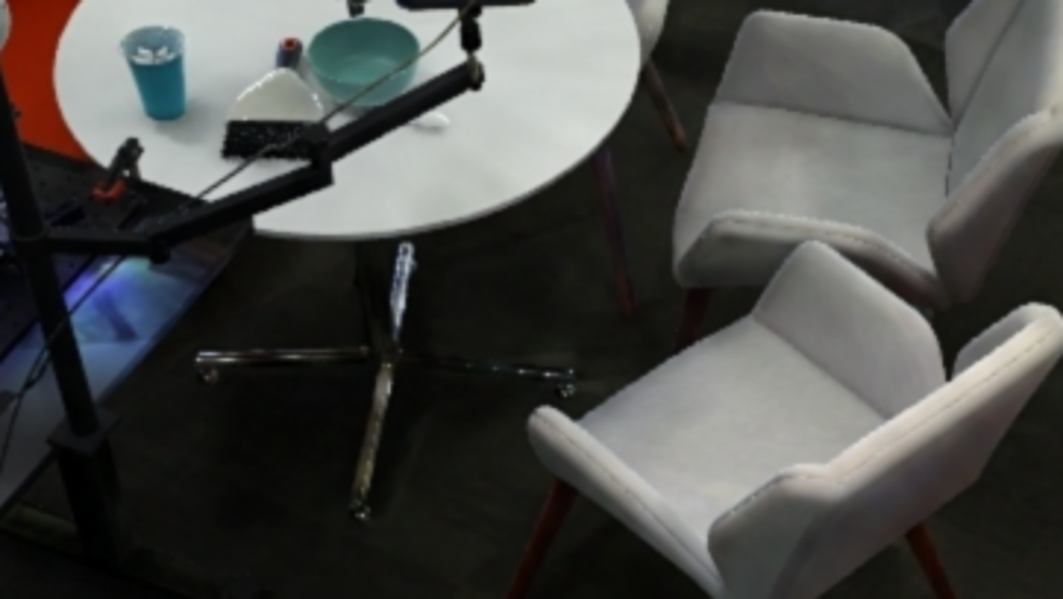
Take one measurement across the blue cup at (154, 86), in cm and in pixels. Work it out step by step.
True span ≈ 13.7 cm
Opposite edges: (154, 27), (154, 120)
Span in the image = 120 − 27 = 93 px
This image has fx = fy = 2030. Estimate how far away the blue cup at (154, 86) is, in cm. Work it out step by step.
Depth = focal length × true span / span in the image = 2030 × 13.7 / 93 = 299.0 cm
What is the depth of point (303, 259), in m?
3.99
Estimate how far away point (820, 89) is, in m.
3.62
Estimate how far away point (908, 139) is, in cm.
363.3
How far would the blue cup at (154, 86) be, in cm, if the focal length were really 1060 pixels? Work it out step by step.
Depth = focal length × true span / span in the image = 1060 × 13.7 / 93 = 156.2 cm
